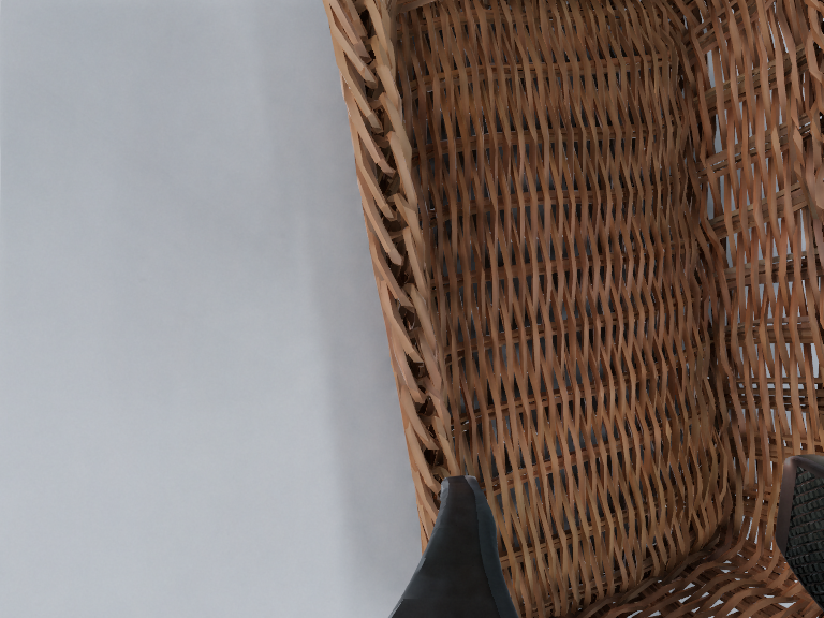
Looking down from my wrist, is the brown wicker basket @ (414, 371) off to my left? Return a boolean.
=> true
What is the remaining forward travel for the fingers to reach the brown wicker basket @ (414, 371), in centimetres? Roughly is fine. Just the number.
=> 5
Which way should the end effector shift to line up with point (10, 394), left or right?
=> left
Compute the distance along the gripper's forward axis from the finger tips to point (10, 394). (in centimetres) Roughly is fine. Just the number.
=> 7
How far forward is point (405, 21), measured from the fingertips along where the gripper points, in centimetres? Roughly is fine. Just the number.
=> 12
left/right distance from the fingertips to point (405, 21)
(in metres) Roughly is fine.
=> left: 0.04
